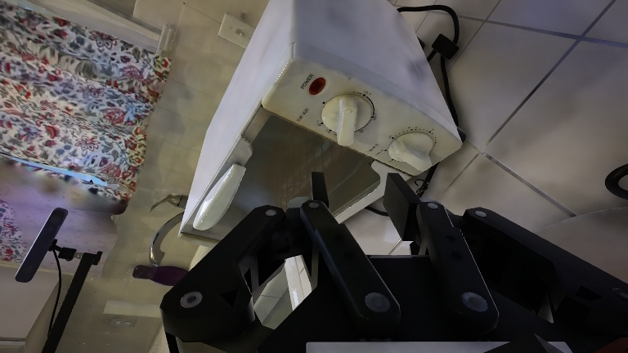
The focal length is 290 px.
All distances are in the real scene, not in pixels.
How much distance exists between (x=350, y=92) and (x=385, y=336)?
17.8 cm

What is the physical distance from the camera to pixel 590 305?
7.9cm

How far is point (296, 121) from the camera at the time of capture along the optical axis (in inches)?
9.39

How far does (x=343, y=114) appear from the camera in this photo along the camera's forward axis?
0.701 feet

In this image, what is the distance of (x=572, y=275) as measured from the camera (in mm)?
90

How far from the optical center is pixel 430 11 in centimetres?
40.9

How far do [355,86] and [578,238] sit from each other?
6.78 inches

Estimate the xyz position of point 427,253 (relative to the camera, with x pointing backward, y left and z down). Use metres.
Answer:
(-0.105, -0.041, 0.028)

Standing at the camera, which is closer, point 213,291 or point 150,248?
point 213,291

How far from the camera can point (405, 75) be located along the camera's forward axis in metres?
0.257

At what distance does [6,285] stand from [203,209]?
4.572ft

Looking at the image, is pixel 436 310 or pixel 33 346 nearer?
pixel 436 310

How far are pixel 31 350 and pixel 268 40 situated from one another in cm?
165.8

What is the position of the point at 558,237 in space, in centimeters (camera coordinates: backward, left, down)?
(-18.6, -15.8, 3.9)

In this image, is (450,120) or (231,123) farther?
(231,123)

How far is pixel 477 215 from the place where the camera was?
12.1 centimetres

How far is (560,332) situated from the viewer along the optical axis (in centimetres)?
7.8
